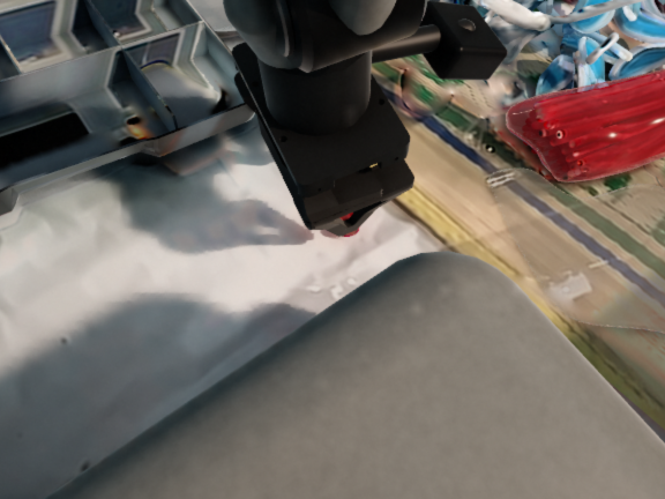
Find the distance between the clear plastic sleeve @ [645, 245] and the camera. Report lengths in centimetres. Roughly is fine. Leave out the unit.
42
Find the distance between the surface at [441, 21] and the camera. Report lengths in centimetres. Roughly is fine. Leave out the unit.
32
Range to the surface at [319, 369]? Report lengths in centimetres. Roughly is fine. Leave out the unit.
19
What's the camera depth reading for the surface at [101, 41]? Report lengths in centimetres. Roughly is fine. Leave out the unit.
50
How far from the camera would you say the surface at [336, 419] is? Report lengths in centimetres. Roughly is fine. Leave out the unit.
18
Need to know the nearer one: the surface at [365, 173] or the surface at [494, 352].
surface at [494, 352]
